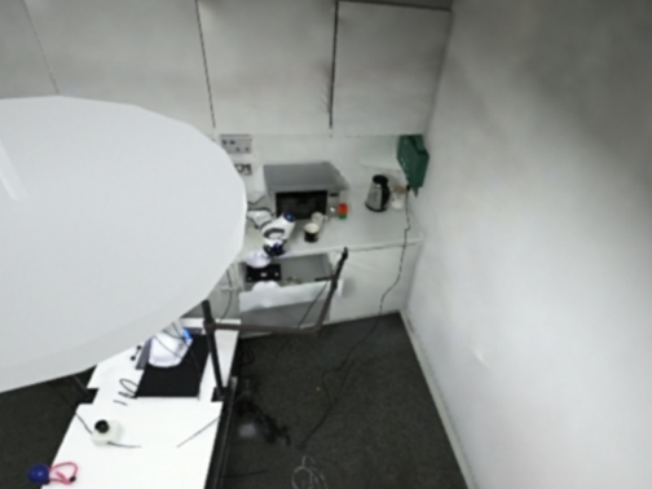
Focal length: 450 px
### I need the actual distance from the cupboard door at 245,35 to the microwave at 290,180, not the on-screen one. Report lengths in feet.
3.0 feet

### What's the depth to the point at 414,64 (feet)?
8.1 feet

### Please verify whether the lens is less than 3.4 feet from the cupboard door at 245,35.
no

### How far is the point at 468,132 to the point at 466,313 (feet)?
3.3 feet

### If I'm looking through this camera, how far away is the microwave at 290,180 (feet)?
9.9 feet

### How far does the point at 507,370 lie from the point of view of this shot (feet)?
6.9 feet

